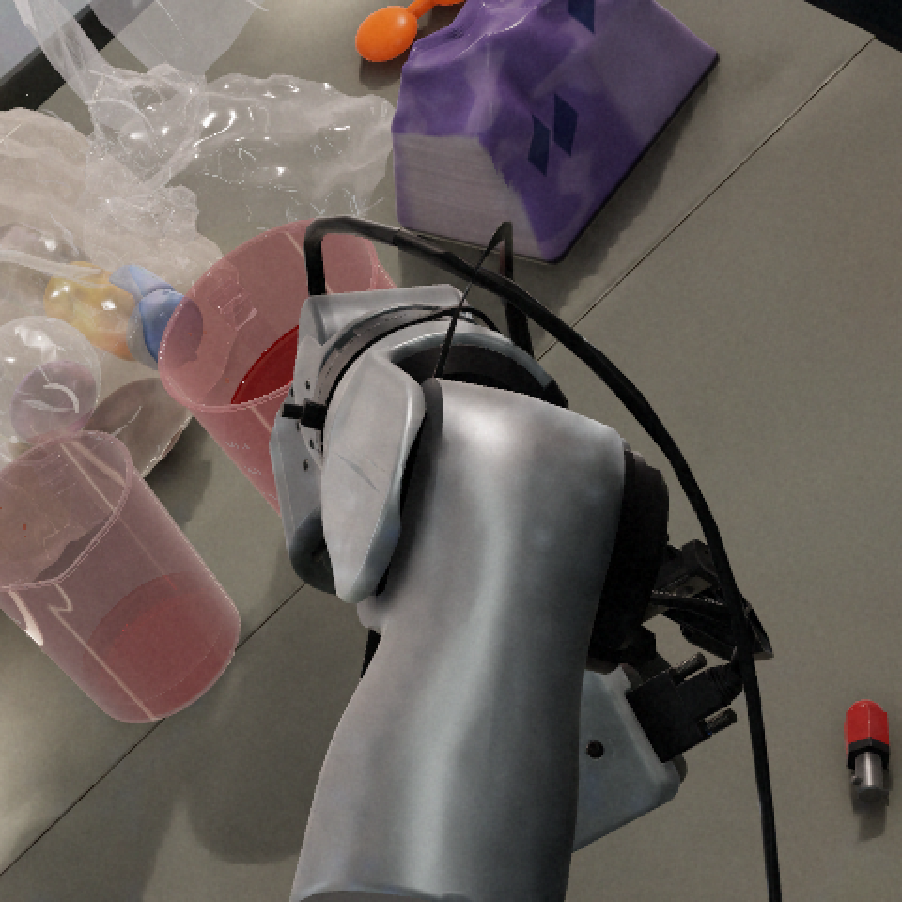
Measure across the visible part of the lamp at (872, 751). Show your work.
Physical span: about 1.5 cm
Opposite edges: (845, 753), (890, 750)
Apparent span = sqrt((890 - 845)^2 + (753 - 750)^2) = 45 px
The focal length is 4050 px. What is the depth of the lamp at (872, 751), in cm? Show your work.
Distance = focal length * physical span / apparent span = 4050 * 1.5 / 45 = 135.0 cm
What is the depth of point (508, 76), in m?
1.62
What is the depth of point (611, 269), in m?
1.62
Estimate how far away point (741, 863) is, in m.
1.38
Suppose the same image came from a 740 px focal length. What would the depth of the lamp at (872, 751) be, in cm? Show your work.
Distance = focal length * physical span / apparent span = 740 * 1.5 / 45 = 24.7 cm
